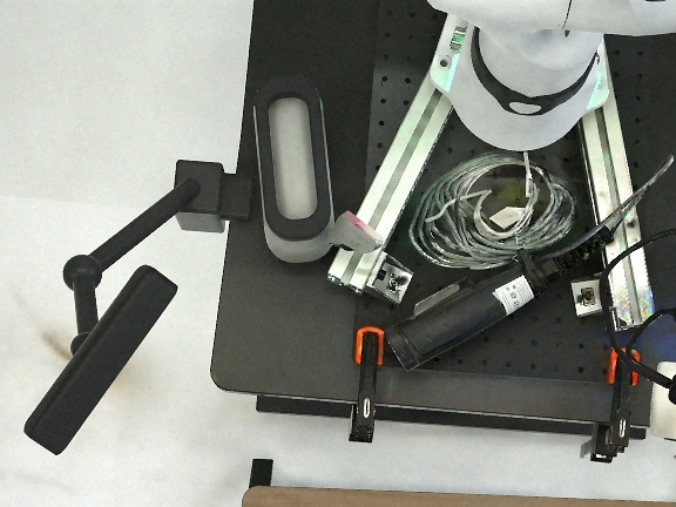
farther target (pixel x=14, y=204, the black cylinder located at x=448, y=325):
Pixel x=14, y=204
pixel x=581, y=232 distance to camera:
1.6 m
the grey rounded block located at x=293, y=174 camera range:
1.5 m
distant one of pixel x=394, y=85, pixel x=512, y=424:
Pixel x=512, y=424
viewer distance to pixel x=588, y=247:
1.5 m
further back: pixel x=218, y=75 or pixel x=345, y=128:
Pixel x=218, y=75
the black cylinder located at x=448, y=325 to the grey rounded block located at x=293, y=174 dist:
0.2 m
